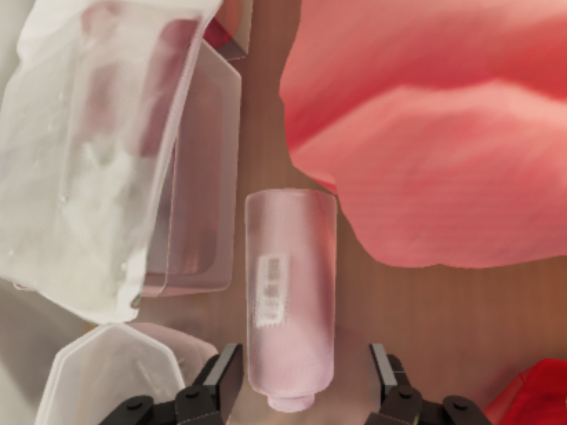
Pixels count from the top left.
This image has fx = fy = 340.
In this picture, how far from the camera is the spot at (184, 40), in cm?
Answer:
about 18.2 centimeters
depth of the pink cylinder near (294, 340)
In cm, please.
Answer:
about 17.0 centimeters
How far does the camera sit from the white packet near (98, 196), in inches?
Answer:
about 7.0 inches
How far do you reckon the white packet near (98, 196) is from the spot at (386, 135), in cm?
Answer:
about 14.2 centimeters
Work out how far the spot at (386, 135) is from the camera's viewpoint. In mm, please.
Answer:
about 117 millimeters
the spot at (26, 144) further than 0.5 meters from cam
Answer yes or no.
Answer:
no
